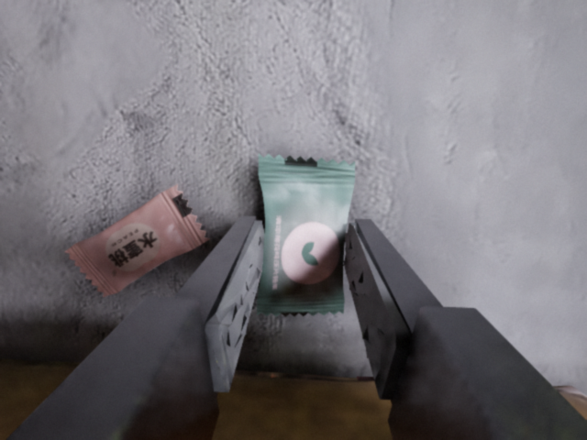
what depth is the pink small snack packet at column 112, row 270 at
Measure in centimeters. No need to be exact. -> 9
How far apart are the pink small snack packet at column 112, row 270 and the green candy packet at column 295, row 224 in real space, point to point (centimeters)? No need to be exact. -> 7
Would the green candy packet at column 295, row 224 be more than 5 cm from the camera in this shot? Yes or no? -> yes
Please tell me the depth of the surface at column 29, row 32 as seen from the camera. Measure in centimeters. No need to be exact. -> 8
The surface at column 59, row 195 — depth (centimeters)? No need to be exact. -> 9
How much distance separates the camera from the surface at column 31, row 41 (centimeters)? No need to be exact. -> 8
So how far away from us is the surface at column 244, row 3 in this picture (centimeters)? No need to be exact. -> 7
Length of the straight line joining the surface at column 359, row 107 and the surface at column 244, row 3 (centimeters)? No need to be exact. -> 5
